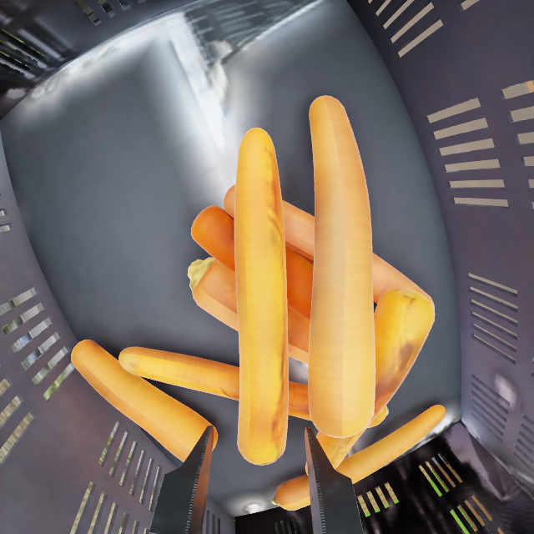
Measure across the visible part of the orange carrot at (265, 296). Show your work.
Actual size ≈ 2.7 cm
Edge pixels: (237, 296), (286, 296)
Size in the image = 286 - 237 = 49 px
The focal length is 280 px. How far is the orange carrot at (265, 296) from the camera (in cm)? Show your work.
Depth = focal length × actual size / size in the image = 280 × 2.7 / 49 = 15.4 cm
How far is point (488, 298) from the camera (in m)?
0.182
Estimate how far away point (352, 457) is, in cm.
24.0
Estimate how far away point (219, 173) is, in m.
0.185
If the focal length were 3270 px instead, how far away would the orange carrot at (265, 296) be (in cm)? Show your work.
Depth = focal length × actual size / size in the image = 3270 × 2.7 / 49 = 180.2 cm
